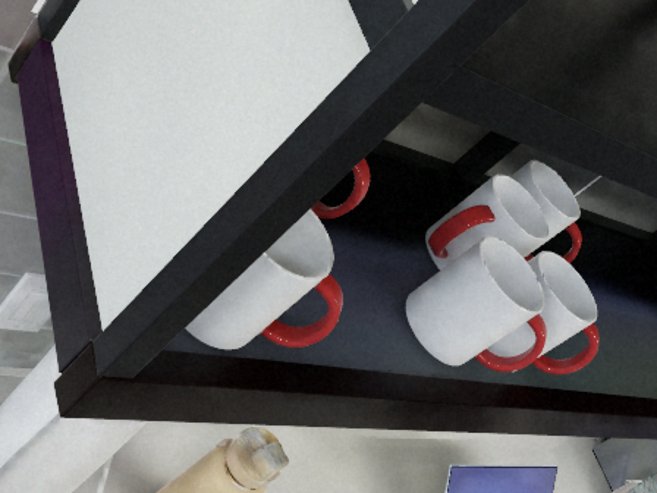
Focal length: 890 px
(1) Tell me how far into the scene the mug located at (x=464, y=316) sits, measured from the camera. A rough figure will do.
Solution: Estimated at 78 cm.
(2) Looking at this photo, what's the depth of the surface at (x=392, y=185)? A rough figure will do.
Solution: About 96 cm.
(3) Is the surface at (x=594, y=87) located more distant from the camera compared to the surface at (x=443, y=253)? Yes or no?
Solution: no
